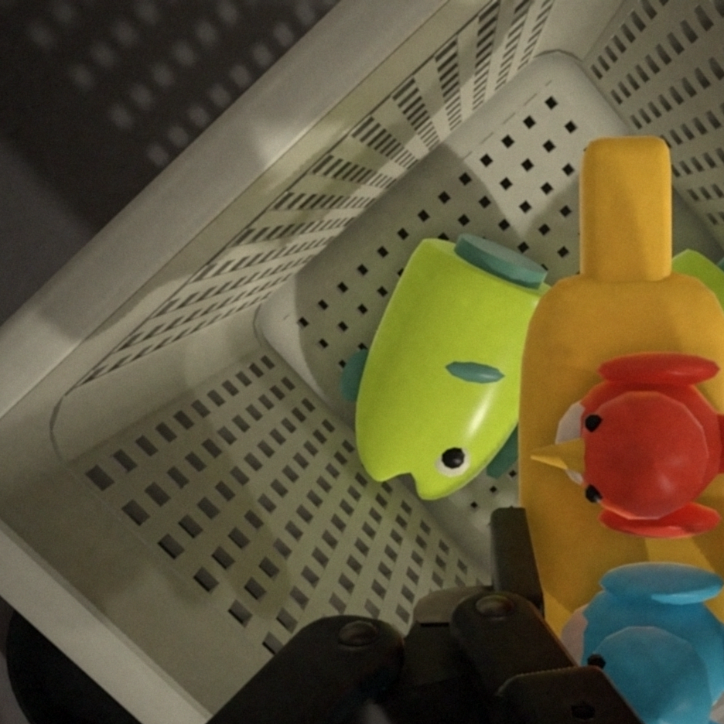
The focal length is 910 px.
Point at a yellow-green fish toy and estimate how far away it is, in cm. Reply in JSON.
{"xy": [442, 316], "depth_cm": 25.0}
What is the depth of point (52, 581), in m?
0.16
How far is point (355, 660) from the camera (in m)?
0.11
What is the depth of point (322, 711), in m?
0.10
